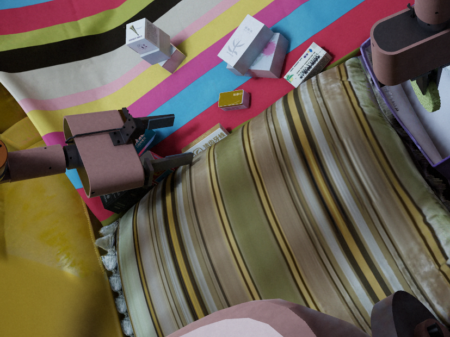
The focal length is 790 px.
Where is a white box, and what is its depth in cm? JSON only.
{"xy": [245, 53], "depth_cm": 123.2}
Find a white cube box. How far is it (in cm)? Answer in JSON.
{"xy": [162, 53], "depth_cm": 132.8}
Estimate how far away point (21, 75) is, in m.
1.388
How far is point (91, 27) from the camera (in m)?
1.470
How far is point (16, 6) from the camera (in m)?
1.470
